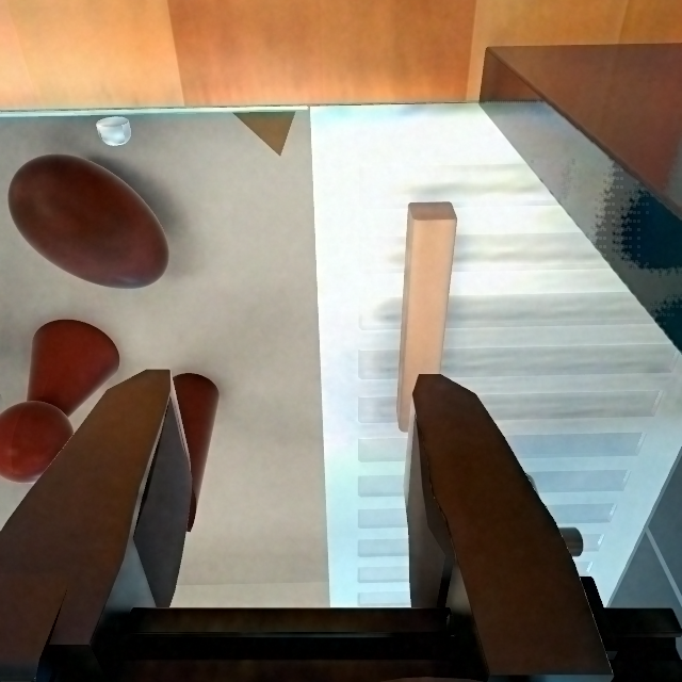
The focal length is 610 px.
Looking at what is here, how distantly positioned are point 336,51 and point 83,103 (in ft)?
0.178

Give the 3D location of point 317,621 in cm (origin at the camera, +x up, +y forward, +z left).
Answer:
(-3.5, 7.6, 0.3)

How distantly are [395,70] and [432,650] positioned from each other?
107 millimetres

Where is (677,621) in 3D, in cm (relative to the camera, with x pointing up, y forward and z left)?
(-3.5, 7.6, -4.2)

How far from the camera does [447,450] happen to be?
8.7cm

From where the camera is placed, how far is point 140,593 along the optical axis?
0.080 metres

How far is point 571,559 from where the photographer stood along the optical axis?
0.237 feet

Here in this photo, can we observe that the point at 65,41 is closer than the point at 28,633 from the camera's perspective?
No

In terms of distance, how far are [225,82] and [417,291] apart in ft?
0.206

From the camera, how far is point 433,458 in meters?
0.086

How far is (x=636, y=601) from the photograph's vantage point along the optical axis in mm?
231

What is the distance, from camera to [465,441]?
0.289ft

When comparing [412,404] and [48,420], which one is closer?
[412,404]

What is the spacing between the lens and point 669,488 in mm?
206

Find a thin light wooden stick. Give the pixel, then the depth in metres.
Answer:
(423,224), 0.137 metres

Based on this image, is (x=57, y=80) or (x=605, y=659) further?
(x=57, y=80)

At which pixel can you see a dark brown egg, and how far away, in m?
(77, 205), 0.204 m

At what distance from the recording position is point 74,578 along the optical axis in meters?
0.072

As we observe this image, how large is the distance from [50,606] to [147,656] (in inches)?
0.56
